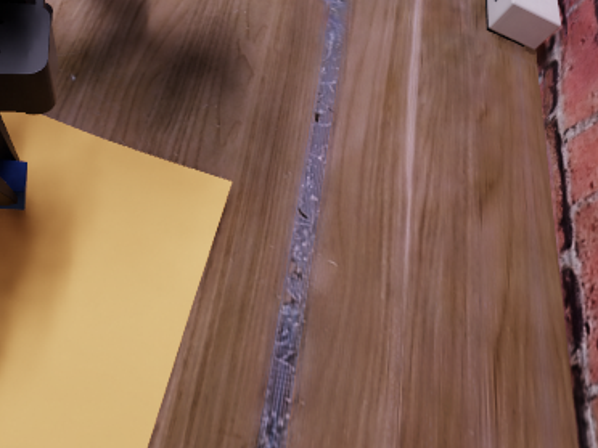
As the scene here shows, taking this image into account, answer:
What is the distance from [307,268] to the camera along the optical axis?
18.65 inches

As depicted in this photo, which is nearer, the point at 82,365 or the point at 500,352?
the point at 82,365

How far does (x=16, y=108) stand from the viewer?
0.277 meters

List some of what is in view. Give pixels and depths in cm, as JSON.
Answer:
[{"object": "white power outlet box", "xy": [529, 13], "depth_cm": 71.3}]

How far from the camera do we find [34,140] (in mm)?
423

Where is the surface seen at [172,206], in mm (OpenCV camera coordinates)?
(-101, -14, 442)

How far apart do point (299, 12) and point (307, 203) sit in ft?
0.791

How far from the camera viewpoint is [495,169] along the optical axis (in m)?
0.625

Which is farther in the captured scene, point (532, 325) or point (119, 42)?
point (532, 325)

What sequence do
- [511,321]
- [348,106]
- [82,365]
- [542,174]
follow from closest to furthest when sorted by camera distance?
[82,365] → [511,321] → [348,106] → [542,174]

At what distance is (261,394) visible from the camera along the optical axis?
1.343 ft

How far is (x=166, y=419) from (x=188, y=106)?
0.882 feet

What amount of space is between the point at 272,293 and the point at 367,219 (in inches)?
4.94

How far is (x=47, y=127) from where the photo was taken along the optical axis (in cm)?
43.2

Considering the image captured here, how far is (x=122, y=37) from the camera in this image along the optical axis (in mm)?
506

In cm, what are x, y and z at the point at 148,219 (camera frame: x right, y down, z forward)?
(-11.7, -0.4, 43.1)

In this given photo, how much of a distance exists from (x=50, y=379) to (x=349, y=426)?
0.710 feet

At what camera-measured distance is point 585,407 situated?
51.7cm
